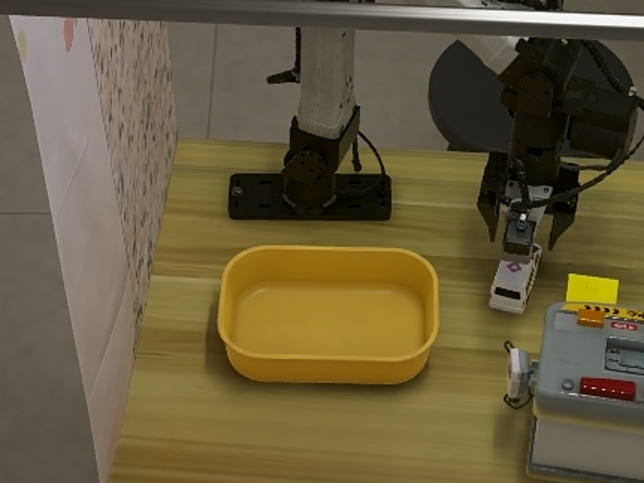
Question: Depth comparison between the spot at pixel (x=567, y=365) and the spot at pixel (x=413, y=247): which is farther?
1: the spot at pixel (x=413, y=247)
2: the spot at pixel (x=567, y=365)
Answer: 1

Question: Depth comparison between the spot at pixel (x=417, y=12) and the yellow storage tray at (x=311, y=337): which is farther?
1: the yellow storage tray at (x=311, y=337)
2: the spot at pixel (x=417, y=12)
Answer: 1

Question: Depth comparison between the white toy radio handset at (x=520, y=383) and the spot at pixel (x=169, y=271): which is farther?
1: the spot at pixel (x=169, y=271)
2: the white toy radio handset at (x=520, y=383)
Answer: 1

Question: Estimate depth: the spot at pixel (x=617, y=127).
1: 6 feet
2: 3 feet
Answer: 1

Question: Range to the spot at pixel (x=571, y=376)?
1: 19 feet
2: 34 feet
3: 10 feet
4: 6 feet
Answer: 4

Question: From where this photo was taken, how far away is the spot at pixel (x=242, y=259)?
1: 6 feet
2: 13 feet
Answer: 1

